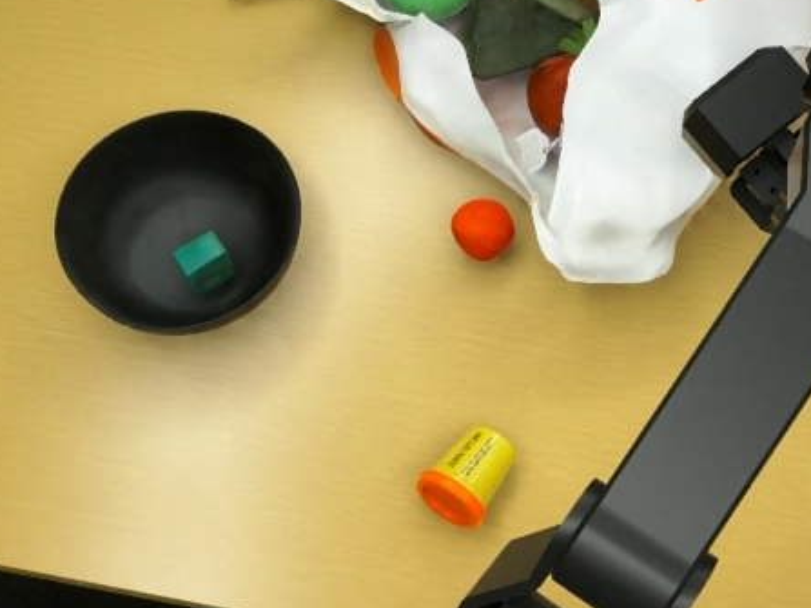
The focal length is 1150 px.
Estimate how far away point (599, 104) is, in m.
0.756
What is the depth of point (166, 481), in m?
0.799
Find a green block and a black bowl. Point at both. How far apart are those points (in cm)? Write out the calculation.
Green block: at (205, 256), depth ~ 81.4 cm
Black bowl: at (156, 207), depth ~ 86.2 cm
Offset in the image plane ~ 6.3 cm
Depth offset = 86.2 - 81.4 = 4.8 cm
Straight-line distance = sqrt(offset in the image plane**2 + depth offset**2) = sqrt(6.3**2 + 4.8**2) = 7.9 cm
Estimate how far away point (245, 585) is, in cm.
77.4
